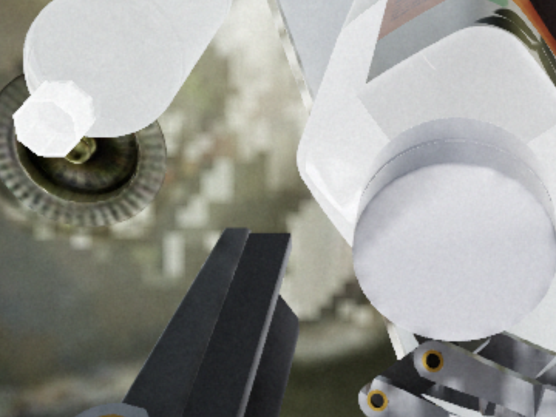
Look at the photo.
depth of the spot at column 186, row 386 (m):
0.151
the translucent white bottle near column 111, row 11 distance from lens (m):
0.444
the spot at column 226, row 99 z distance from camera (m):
0.623
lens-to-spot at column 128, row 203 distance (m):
0.670
